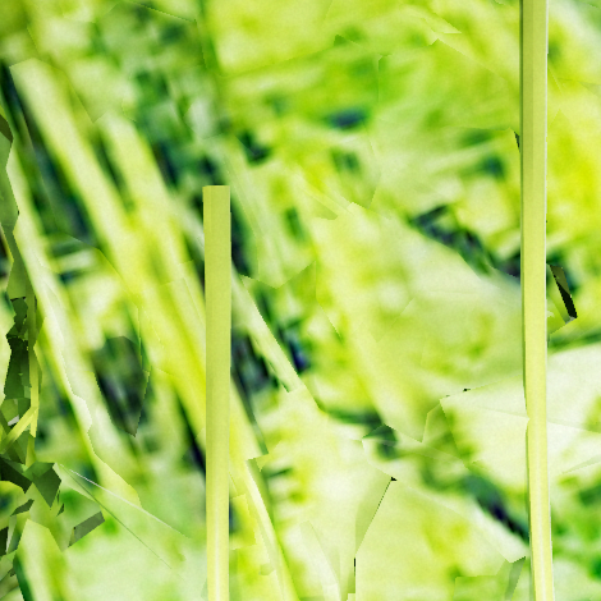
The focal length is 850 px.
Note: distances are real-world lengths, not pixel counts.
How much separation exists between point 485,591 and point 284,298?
58 millimetres

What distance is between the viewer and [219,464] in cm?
12.6

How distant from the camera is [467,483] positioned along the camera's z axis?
0.135 metres

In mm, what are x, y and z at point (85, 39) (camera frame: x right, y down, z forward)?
(-33, -40, 129)

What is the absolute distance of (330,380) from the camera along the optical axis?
145mm

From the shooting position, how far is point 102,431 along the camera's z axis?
0.443ft

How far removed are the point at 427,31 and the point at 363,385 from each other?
0.183ft

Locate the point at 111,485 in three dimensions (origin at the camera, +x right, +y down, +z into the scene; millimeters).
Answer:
(-30, 29, 131)

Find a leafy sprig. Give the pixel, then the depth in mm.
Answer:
(218, 483), 126 mm

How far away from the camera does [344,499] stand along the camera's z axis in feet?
0.473

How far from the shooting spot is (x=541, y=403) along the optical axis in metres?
0.131

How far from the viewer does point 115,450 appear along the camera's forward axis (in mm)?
134

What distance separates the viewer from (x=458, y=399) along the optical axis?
0.417 ft
